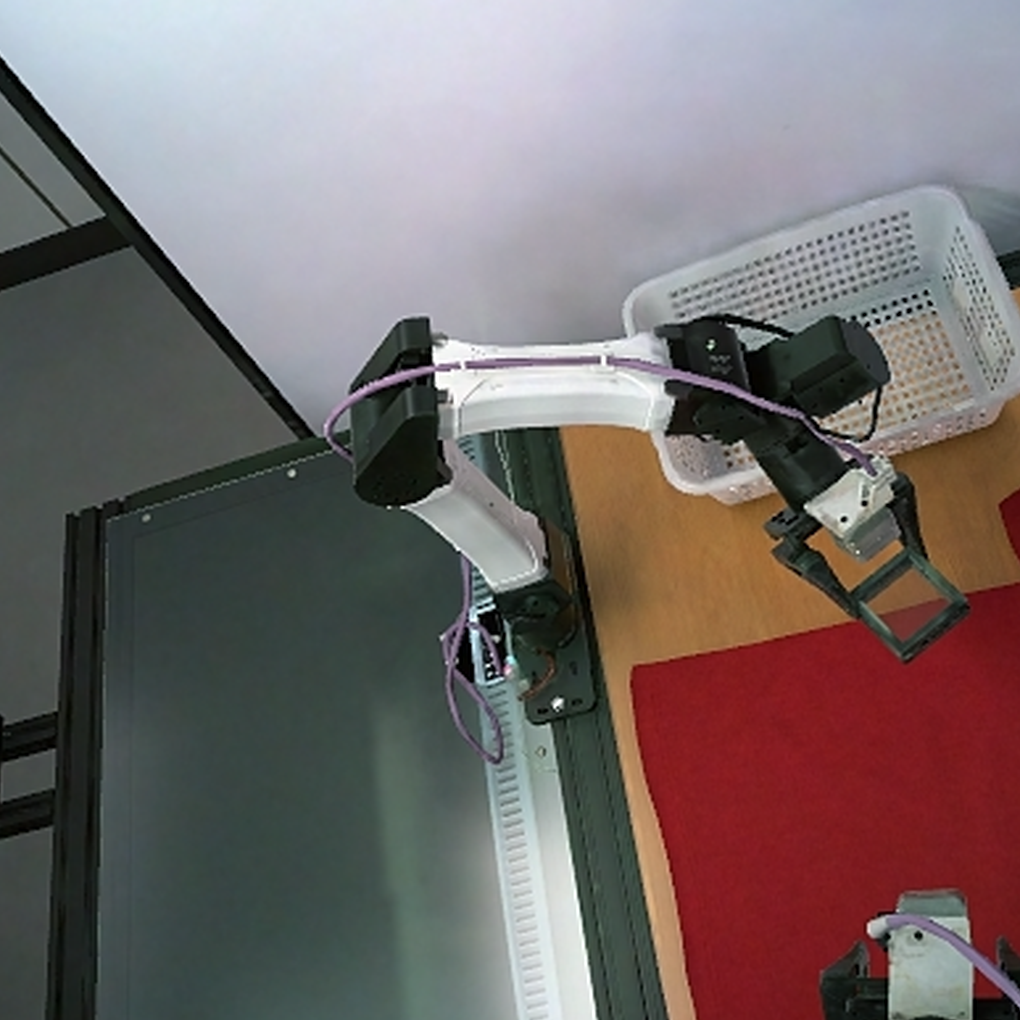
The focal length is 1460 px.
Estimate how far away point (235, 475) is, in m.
1.678
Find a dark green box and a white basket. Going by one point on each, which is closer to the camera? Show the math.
Dark green box: at (910, 620), depth ≈ 117.0 cm
White basket: at (934, 212), depth ≈ 143.9 cm
Comparison: 117.0 < 143.9
Closer to the camera: dark green box
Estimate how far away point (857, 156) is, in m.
1.399
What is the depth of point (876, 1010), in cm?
92.2
